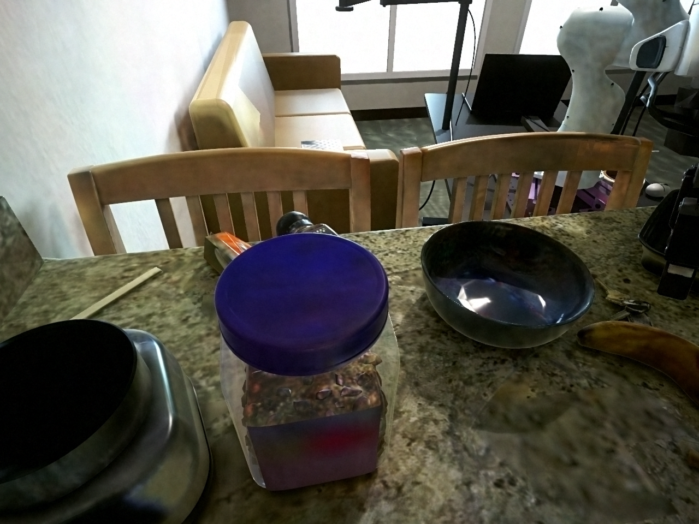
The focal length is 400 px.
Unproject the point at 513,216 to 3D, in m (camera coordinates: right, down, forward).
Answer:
(0.332, -0.091, 0.809)

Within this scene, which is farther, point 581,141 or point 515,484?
point 581,141

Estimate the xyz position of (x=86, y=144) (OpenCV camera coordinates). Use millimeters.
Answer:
(-487, -217, 737)

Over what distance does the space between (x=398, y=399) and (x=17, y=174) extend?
58.5 centimetres

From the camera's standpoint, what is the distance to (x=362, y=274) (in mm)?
269

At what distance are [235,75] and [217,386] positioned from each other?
59.77 inches

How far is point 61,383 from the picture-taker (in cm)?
26.8

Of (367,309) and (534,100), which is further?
(534,100)

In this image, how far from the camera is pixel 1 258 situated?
1.548 feet

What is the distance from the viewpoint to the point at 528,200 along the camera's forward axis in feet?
3.31

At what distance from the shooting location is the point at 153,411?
290 mm

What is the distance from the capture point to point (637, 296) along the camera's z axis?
1.650 ft

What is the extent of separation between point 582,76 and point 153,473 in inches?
41.98

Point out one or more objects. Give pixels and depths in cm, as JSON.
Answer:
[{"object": "chair", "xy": [113, 180], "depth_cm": 62.7}, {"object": "laptop", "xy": [525, 81], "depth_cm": 153.9}, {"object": "dark bowl", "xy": [510, 306], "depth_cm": 47.3}]

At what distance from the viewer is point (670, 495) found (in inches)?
12.73

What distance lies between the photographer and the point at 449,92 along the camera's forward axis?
144.0cm

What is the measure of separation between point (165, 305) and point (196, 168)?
0.885 feet

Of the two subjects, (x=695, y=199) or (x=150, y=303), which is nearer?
(x=695, y=199)
